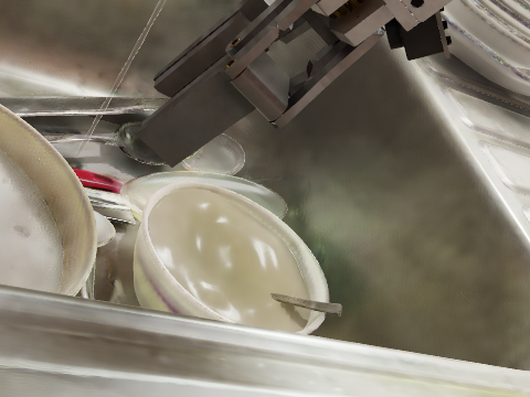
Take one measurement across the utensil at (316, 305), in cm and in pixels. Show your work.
True size ≈ 3.9 cm
Opposite edges: (272, 298), (342, 310)
Size in the image = √((342 − 272)² + (310 − 298)²) = 71 px
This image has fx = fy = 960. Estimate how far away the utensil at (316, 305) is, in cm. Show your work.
Distance = focal length × true size ÷ size in the image = 960 × 3.9 ÷ 71 = 52.7 cm
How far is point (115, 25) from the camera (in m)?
0.65
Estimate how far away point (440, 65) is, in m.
0.61
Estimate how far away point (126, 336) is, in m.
0.28
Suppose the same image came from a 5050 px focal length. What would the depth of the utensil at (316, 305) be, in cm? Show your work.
Distance = focal length × true size ÷ size in the image = 5050 × 3.9 ÷ 71 = 277.4 cm
